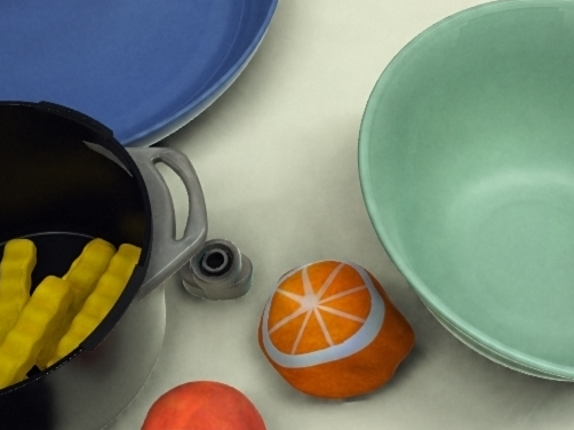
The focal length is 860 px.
Question: please estimate depth for the surface at (165,272)
Answer: 300 millimeters.

Question: please estimate depth for the mint green bowl at pixel (534,208)
Answer: 387 millimeters.

Question: please estimate depth for the small grey knob at pixel (215,262)
Answer: 376 millimeters.

Question: please estimate depth for the orange toy food at pixel (335,319)
Answer: 329 millimeters.

Question: please estimate depth for the surface at (209,95)
Answer: 388 millimeters.

Question: please estimate depth for the surface at (379,292)
Answer: 338 millimeters.

Question: Which has the lower depth value, the surface at (375,427) or the surface at (154,93)?
Answer: The surface at (375,427).

